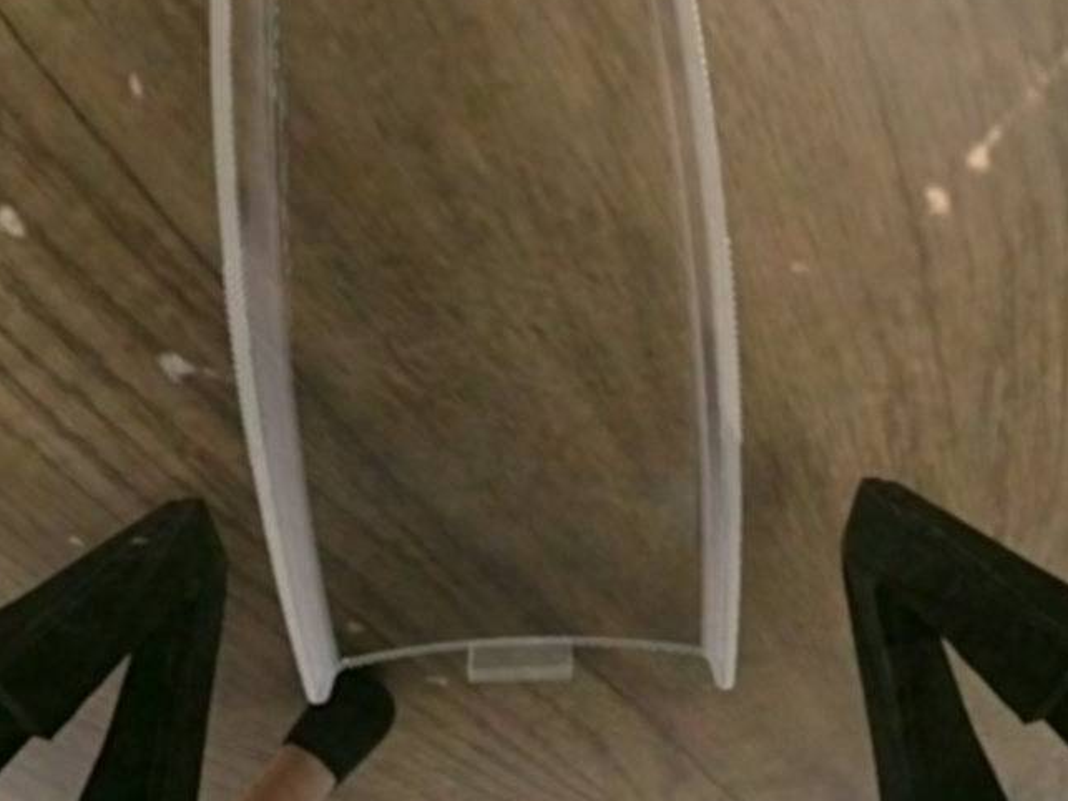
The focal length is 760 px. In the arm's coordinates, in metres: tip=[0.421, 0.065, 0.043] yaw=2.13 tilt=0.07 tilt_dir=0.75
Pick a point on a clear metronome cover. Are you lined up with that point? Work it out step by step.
Clear metronome cover: pixel (482, 160)
Going straight down, the gripper lands at: (529, 455)
Offset right in the image ≈ -0.004 m
Offset up in the image ≈ 0.046 m
Image right, in the arm's axes = (cos(yaw), sin(yaw)) = (cos(2.13), sin(2.13)) = (-0.531, 0.848)
Image up, in the arm's axes = (-sin(yaw), cos(yaw)) = (-0.848, -0.531)
Move = offset right * image right + offset up * image up = -0.004 * (-0.531, 0.848) + 0.046 * (-0.848, -0.531) = (-0.037, -0.028) m
Goal = tip + move = (0.421, 0.065) + (-0.037, -0.028) = (0.384, 0.037) m
Length of the move = sqrt((-0.037)^2 + (-0.028)^2) = 0.046 m
Lined up (within 0.02 m)? 0.046 >= 0.02, so no
